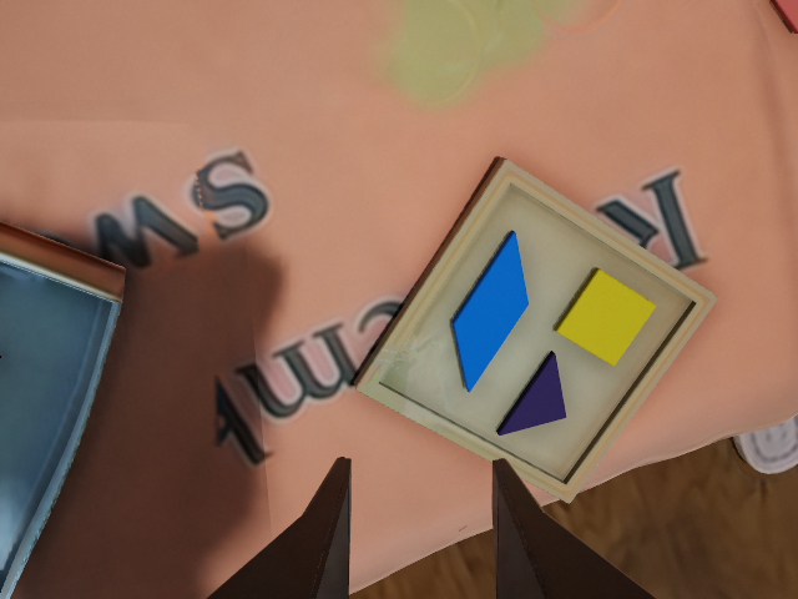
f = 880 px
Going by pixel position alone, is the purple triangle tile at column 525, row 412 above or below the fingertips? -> above
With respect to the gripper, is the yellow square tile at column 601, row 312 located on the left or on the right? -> right
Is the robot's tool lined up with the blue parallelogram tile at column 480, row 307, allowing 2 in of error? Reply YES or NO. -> YES
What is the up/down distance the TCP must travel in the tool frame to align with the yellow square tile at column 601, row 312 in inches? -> up by 0.3 in
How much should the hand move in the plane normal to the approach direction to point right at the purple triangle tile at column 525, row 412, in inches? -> right by 1.8 in; down by 1.3 in
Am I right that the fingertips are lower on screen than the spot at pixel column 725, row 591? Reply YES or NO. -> NO
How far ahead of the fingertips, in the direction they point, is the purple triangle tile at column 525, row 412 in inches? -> around 6.5 in
